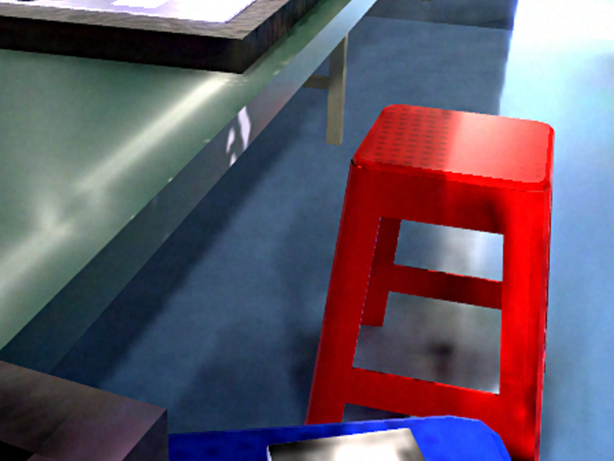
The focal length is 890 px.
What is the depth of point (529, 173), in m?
1.21
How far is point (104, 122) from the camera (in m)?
0.42
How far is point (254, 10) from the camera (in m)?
0.56
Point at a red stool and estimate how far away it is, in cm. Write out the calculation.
Pixel: (417, 170)
Edge pixels: (331, 269), (547, 307)
Size in pixels = √((547 - 331)² + (307 - 269)²) = 219 px
Physical size ≈ 30.7 cm
Depth = focal length × physical size / size in pixels = 890 × 30.7 / 219 = 124.8 cm
